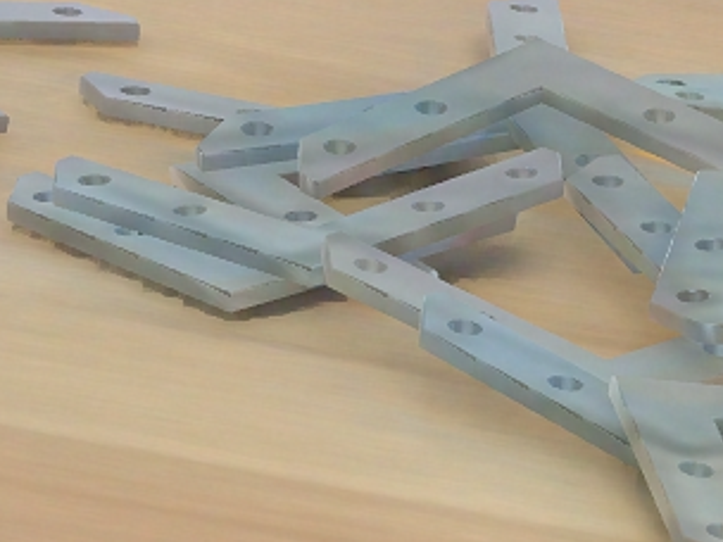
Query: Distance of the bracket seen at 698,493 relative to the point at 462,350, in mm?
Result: 38
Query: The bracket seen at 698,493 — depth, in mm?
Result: 673
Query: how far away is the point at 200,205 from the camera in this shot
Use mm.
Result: 744
